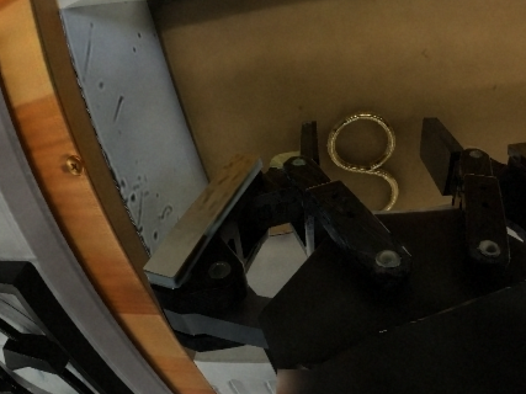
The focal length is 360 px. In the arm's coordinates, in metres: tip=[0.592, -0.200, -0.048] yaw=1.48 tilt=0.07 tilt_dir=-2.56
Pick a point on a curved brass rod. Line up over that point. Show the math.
Curved brass rod: pixel (371, 116)
Spot straight below the gripper: (366, 126)
Offset right in the picture ≈ 0.002 m
Offset up in the picture ≈ 0.007 m
Picture right, in the arm's axes = (cos(yaw), sin(yaw)) = (cos(1.48), sin(1.48)) = (0.091, 0.996)
Picture up, in the arm's axes = (-sin(yaw), cos(yaw)) = (-0.996, 0.091)
Move = offset right × picture right + offset up × picture up = 0.002 × (0.091, 0.996) + 0.007 × (-0.996, 0.091) = (-0.007, 0.003) m
Target = tip + move = (0.592, -0.200) + (-0.007, 0.003) = (0.585, -0.197) m
Length of the move = √((-0.007)² + 0.003²) = 0.008 m
Lined up to begin with (within 0.02 m)? 0.008 < 0.02, so yes
